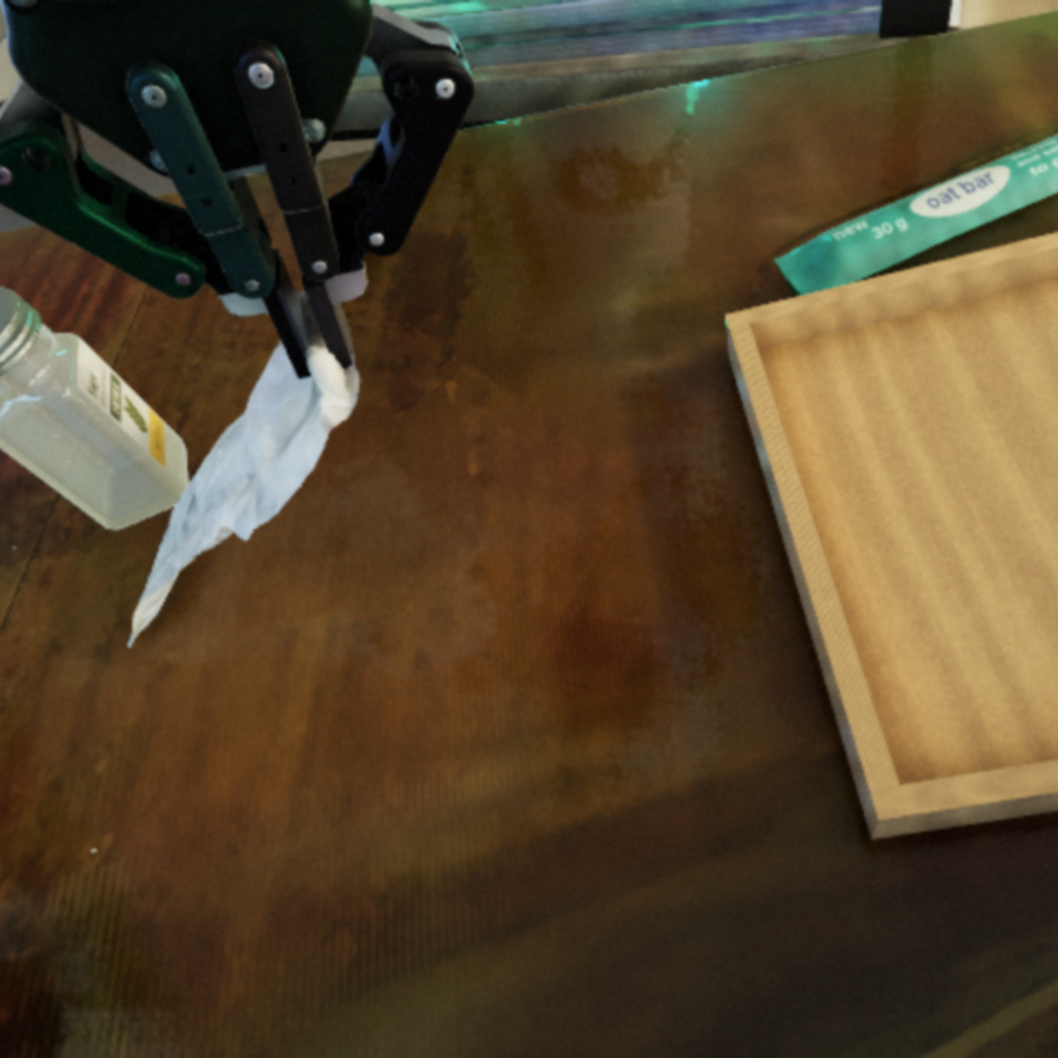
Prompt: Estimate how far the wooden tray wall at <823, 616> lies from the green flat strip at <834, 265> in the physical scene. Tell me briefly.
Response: approx 17.7 centimetres

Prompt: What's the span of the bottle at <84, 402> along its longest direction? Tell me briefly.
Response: It comes to about 9.0 centimetres.

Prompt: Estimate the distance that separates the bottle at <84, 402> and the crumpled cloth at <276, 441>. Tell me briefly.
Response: 9.9 centimetres

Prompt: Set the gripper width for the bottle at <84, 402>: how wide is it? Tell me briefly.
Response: I'd say 5.3 centimetres.

